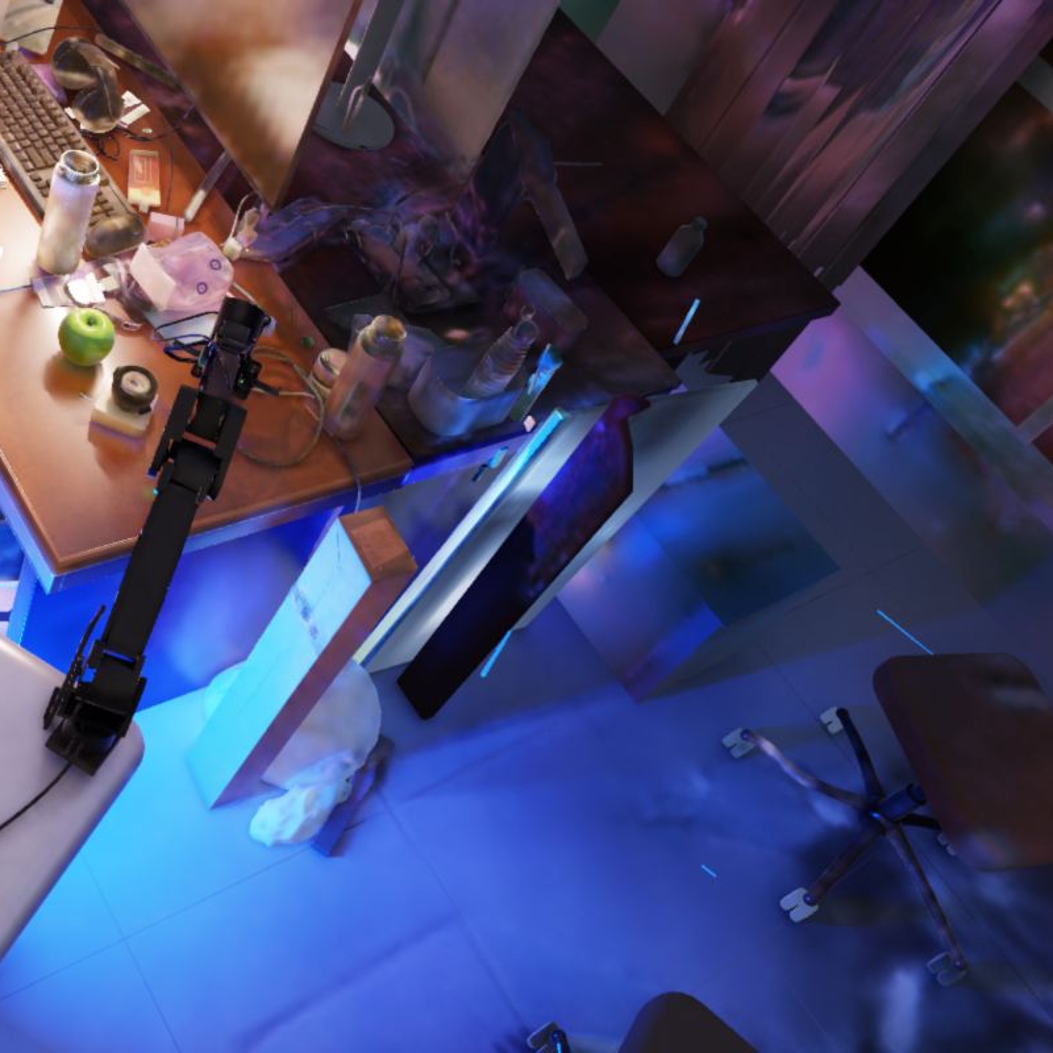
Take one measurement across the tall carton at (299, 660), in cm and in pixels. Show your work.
Real size: about 13.9 cm
Opposite edges: (263, 633), (331, 684)
Apparent size = sqrt((331 - 263)^2 + (684 - 633)^2) = 85 px
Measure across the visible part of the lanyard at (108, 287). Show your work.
Real size: about 12.7 cm
Opposite edges: (73, 272), (151, 307)
Apparent size = sqrt((151 - 73)^2 + (307 - 272)^2) = 85 px
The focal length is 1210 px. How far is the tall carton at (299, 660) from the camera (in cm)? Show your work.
Distance from the camera = focal length * real size / apparent size = 1210 * 13.9 / 85 = 197.9 cm
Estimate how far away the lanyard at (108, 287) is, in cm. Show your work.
Distance from the camera = focal length * real size / apparent size = 1210 * 12.7 / 85 = 180.8 cm
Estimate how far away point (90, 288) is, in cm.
187.6
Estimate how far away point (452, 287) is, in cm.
222.7
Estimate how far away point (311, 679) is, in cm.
193.0
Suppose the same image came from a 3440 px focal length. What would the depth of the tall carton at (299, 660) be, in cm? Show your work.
Distance from the camera = focal length * real size / apparent size = 3440 * 13.9 / 85 = 562.5 cm
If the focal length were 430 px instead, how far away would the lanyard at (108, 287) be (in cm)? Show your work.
Distance from the camera = focal length * real size / apparent size = 430 * 12.7 / 85 = 64.2 cm
